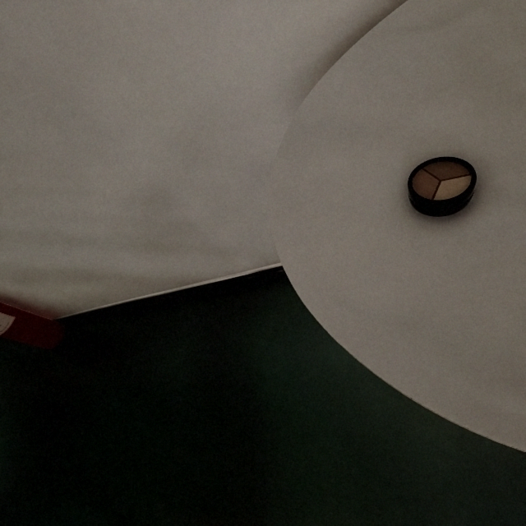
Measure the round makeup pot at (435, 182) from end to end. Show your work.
True size ~ 5.2 cm
Edges: (442, 157), (442, 216)
Size in pixels = 216 - 157 = 59 px
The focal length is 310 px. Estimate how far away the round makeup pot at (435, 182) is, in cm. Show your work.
Distance = focal length * true size / size in pixels = 310 * 5.2 / 59 = 27.3 cm
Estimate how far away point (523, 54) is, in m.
0.307
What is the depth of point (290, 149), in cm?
38.1
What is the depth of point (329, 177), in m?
0.335
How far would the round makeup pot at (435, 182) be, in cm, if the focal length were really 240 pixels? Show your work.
Distance = focal length * true size / size in pixels = 240 * 5.2 / 59 = 21.2 cm
